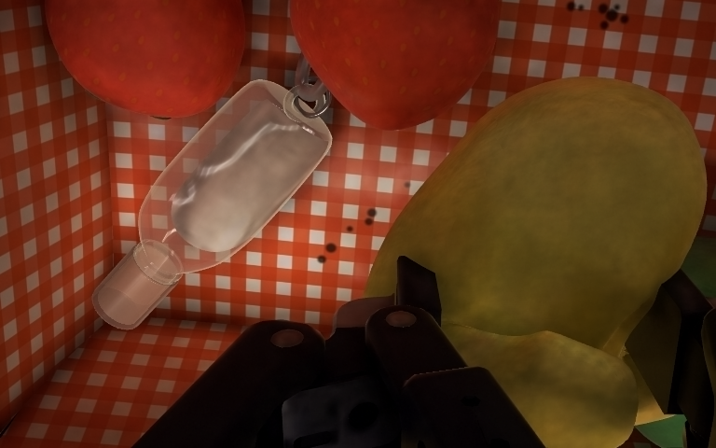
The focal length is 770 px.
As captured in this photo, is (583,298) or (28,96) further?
(28,96)

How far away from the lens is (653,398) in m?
0.159

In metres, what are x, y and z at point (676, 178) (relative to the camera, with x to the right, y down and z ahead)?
(0.057, -0.008, 0.138)

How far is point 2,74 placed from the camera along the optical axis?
0.197m

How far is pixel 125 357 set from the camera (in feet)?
0.835

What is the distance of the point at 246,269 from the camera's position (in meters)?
0.266

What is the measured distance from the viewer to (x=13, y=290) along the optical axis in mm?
217

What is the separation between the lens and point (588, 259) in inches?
5.31

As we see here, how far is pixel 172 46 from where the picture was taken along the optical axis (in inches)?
7.44

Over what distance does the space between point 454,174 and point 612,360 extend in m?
0.045

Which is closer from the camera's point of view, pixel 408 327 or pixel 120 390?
pixel 408 327

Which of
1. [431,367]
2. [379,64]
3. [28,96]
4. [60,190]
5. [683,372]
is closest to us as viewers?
[431,367]

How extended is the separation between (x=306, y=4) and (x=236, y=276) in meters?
0.113

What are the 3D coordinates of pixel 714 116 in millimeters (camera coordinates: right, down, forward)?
(109, -33, 235)

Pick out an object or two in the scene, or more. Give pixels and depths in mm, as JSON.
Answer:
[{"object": "small clear bottle", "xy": [238, 170], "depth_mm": 226}]

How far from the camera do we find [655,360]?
144mm

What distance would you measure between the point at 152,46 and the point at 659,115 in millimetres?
119

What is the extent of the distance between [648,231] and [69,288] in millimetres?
179
